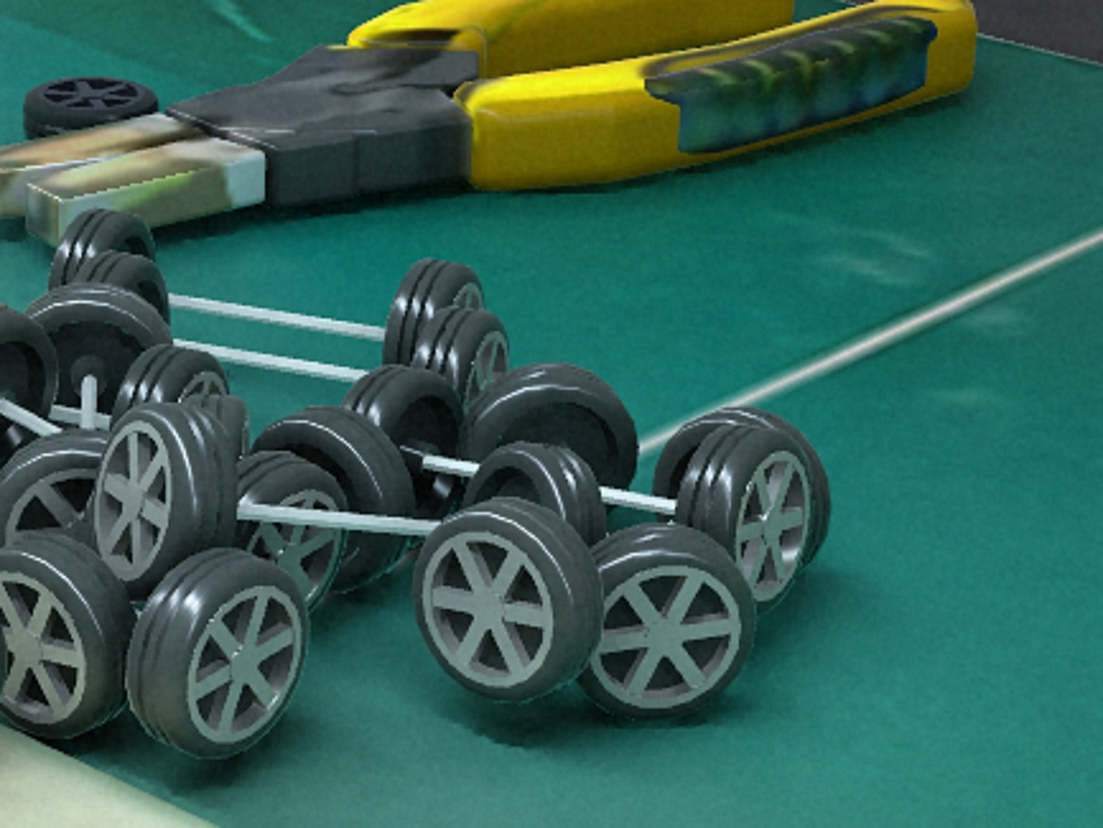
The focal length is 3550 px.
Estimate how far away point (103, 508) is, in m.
0.37
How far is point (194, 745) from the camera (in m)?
0.35
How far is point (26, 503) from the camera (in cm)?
37.7
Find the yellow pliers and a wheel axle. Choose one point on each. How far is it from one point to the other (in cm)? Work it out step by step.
Yellow pliers: at (472, 59), depth ≈ 55.0 cm
Wheel axle: at (202, 633), depth ≈ 34.6 cm
Gap across the image ≈ 7.7 cm
Depth gap = 55.0 - 34.6 = 20.4 cm
Distance = sqrt(gap across the image^2 + depth gap^2) = sqrt(7.7^2 + 20.4^2) = 21.8 cm
